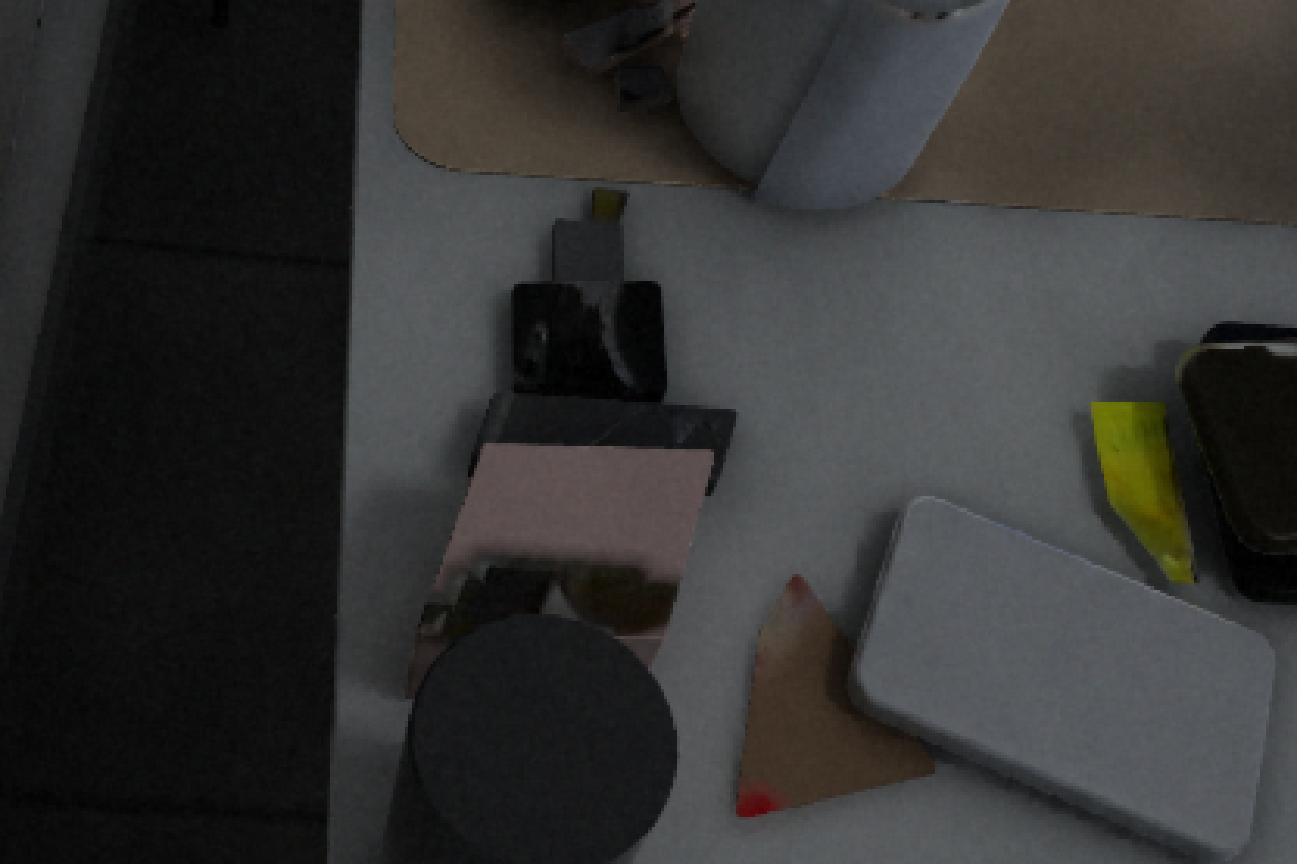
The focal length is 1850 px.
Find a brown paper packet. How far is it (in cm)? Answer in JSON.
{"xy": [793, 694], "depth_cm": 51.3}
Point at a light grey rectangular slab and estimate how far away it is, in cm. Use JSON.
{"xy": [1061, 640], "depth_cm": 52.3}
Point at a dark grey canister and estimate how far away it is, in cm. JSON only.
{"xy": [528, 825], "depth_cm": 38.0}
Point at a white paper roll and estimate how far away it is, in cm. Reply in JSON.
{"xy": [805, 29], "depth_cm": 55.0}
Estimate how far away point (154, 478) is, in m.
1.35
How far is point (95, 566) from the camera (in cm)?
130.4
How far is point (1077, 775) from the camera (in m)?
0.50
